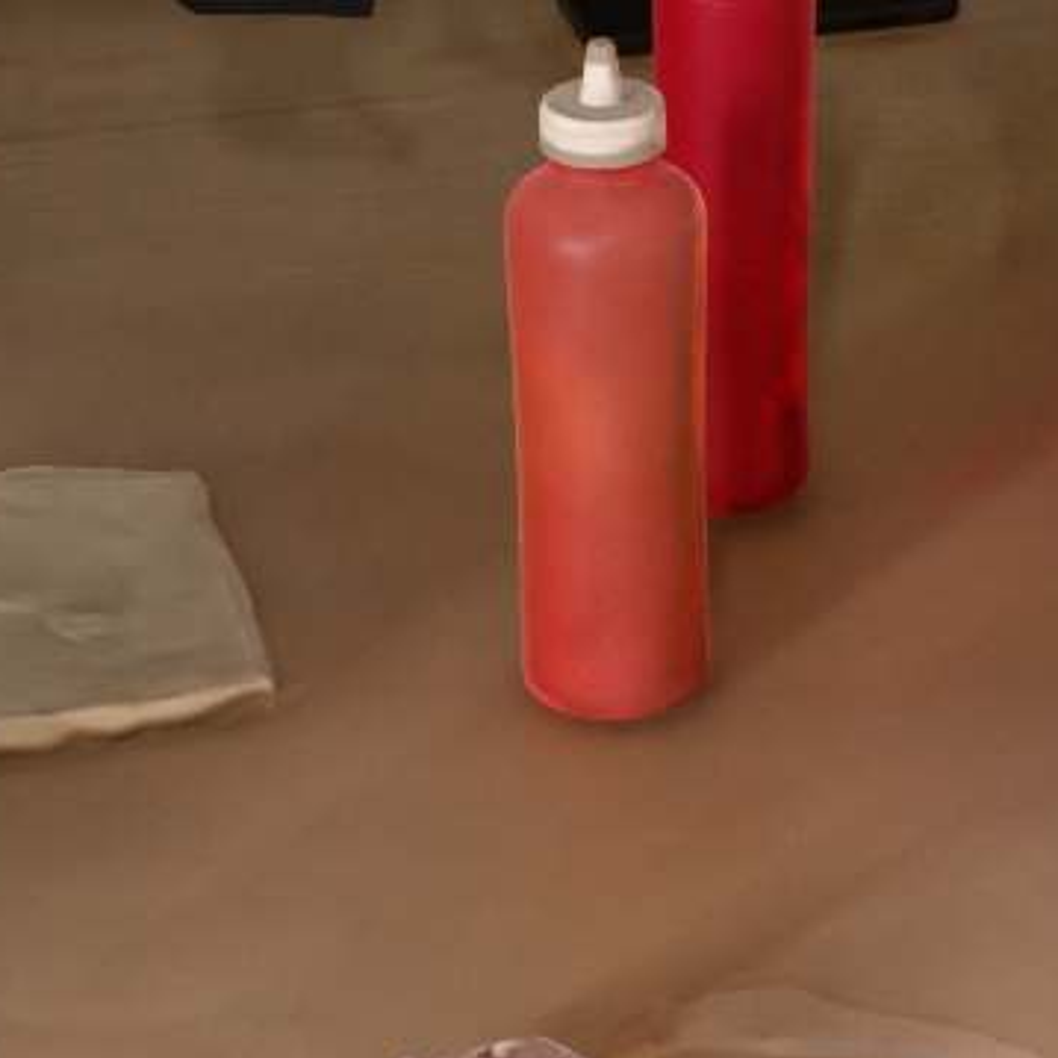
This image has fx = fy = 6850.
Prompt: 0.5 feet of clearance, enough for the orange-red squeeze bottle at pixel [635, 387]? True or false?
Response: True.

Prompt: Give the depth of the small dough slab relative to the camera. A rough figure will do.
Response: 8 feet.

